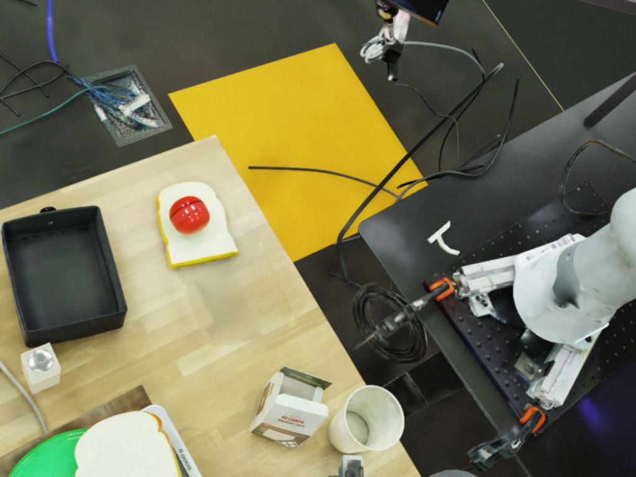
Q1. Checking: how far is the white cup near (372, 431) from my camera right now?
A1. Around 1.112 metres.

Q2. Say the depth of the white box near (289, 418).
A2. Roughly 0.990 metres.

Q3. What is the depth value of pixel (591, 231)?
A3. It's 1.421 metres away.

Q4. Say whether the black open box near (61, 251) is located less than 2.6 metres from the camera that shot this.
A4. yes

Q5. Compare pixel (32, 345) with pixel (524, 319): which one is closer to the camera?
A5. Pixel (32, 345) is nearer.

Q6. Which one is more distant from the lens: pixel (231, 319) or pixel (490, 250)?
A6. Pixel (490, 250) sits farther back.

